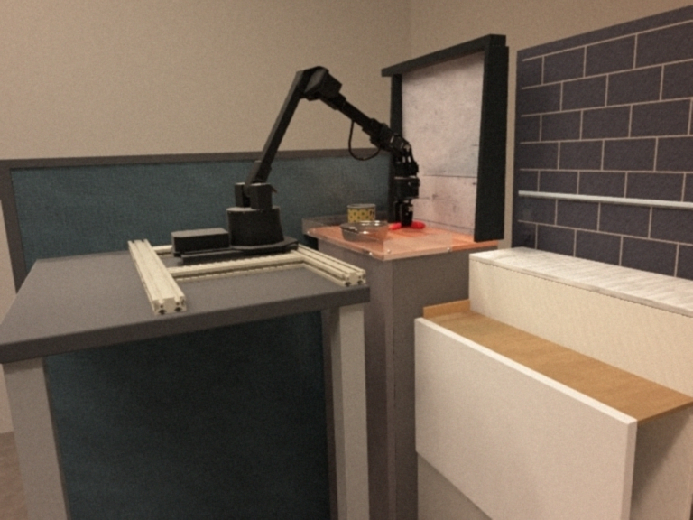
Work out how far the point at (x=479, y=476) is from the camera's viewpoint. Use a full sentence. From the look of it, the point at (x=479, y=476) is 35.1 inches from the camera.
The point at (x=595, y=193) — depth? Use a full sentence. The point at (x=595, y=193) is at a depth of 36.9 inches.
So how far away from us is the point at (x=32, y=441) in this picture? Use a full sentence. Seen from the camera, the point at (x=32, y=441) lies at a depth of 24.7 inches.
